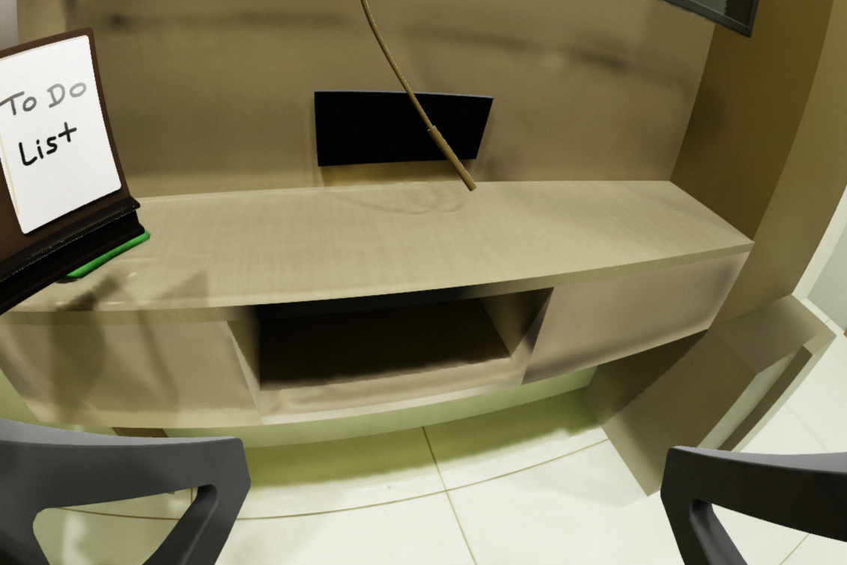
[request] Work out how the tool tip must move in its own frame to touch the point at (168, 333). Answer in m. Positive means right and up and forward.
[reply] -0.29, -0.04, 0.23
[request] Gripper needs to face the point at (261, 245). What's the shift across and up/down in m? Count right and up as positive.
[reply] -0.23, 0.04
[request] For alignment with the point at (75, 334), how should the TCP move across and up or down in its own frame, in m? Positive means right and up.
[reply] -0.39, -0.05
